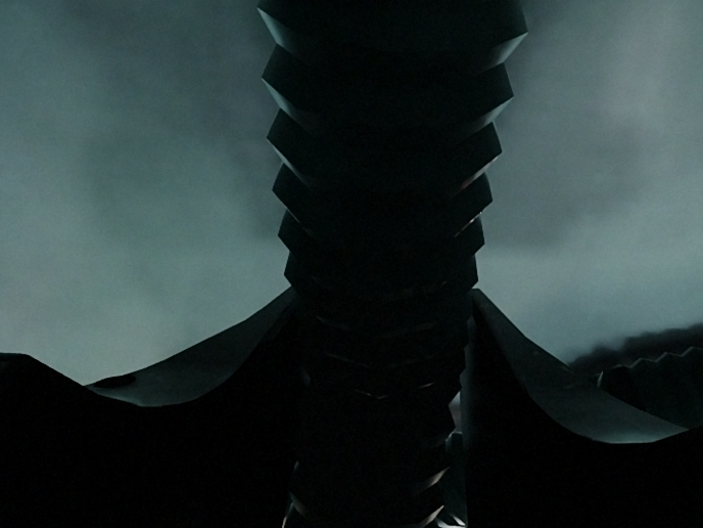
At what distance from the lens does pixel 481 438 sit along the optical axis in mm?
107

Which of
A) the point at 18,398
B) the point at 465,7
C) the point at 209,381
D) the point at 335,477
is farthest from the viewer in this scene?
the point at 335,477

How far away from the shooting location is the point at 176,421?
0.212 feet

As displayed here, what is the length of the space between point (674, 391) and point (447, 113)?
164 mm

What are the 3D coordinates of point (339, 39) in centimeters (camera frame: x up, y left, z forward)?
(2.5, 0.1, 6.1)

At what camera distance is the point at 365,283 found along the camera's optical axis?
85 mm

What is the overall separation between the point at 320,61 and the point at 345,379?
6.1cm

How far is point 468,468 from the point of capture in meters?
0.12

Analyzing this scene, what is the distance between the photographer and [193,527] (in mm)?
74

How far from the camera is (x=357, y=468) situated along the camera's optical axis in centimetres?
11.3

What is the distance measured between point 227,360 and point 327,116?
0.04 meters

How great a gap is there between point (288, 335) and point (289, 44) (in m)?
0.06

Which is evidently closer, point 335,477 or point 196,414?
point 196,414

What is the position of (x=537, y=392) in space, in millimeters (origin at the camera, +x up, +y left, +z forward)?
(-19, -28, 82)

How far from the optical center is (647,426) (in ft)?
0.22

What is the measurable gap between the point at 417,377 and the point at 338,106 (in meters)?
0.06

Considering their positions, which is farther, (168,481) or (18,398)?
(168,481)

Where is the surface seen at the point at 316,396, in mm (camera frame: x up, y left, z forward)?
(-28, 7, 121)

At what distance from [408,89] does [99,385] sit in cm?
5.5

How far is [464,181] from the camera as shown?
0.07 metres

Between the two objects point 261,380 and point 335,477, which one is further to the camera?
point 335,477

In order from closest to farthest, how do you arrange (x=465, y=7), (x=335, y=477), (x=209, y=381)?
(x=465, y=7) < (x=209, y=381) < (x=335, y=477)

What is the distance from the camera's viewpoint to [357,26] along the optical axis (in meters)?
0.06
